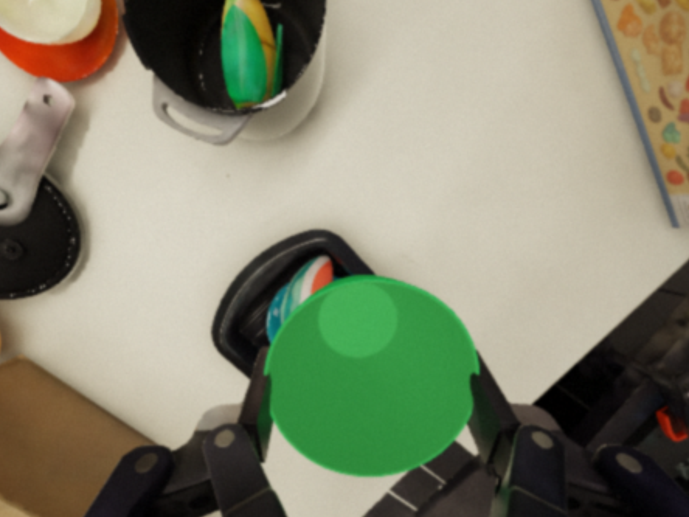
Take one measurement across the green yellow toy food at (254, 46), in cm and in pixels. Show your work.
True size ≈ 4.2 cm
Opposite edges: (222, 46), (282, 46)
Apparent size = 282 − 222 = 60 px
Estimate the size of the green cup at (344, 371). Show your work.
True size ≈ 7.8 cm
Opposite edges: (267, 356), (471, 397)
Apparent size = √((471 − 267)² + (397 − 356)²) = 208 px
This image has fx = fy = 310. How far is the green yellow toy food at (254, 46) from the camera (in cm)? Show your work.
Distance = focal length × true size / apparent size = 310 × 4.2 / 60 = 21.7 cm
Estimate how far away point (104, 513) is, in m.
0.070
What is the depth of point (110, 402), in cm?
32.5
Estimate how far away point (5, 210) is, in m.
0.242
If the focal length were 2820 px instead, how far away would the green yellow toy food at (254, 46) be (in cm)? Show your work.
Distance = focal length × true size / apparent size = 2820 × 4.2 / 60 = 197.4 cm
